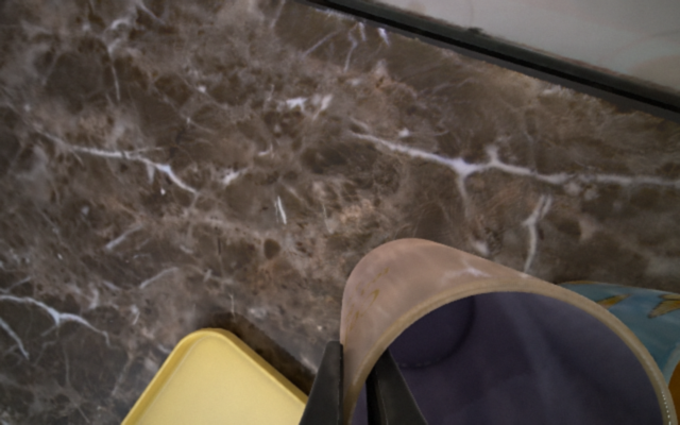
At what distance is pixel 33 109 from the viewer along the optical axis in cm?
31.6

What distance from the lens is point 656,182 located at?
231 millimetres

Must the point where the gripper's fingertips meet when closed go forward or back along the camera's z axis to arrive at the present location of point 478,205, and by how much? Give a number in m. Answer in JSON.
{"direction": "forward", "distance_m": 0.146}

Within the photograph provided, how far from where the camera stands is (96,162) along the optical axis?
29.8 cm

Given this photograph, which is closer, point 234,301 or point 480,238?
point 480,238

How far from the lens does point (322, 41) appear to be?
0.28m

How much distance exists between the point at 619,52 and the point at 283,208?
31.7cm

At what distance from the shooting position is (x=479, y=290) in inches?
2.92

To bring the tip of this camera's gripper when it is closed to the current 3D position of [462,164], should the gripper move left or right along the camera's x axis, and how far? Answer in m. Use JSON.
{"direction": "right", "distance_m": 0.099}

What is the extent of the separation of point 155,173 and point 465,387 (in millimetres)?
305

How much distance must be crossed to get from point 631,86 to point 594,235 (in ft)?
0.46

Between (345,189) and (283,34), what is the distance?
0.540 ft

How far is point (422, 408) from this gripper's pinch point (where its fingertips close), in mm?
80

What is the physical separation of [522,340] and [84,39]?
0.47 metres

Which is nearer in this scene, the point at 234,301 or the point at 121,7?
the point at 234,301

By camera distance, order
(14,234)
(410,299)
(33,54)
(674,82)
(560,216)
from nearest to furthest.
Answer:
(410,299) < (560,216) < (674,82) < (14,234) < (33,54)

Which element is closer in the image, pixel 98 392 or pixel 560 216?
pixel 560 216

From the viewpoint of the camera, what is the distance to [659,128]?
23.5 centimetres

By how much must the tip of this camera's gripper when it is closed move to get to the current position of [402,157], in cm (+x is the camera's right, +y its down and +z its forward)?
(4.9, -9.4, 15.9)

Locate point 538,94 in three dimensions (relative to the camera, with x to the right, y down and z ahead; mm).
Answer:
(166, -99, 250)

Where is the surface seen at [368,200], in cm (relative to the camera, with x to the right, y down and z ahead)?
(2.4, -1.1, 25.8)

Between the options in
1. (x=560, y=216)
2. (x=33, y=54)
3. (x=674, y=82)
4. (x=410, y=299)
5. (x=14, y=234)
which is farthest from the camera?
(x=33, y=54)

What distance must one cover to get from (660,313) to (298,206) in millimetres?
231

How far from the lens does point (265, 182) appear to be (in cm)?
27.2

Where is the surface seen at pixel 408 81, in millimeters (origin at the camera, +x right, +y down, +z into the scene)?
(61, -117, 266)

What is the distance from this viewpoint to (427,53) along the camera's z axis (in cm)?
26.6

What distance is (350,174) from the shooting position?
0.26 metres
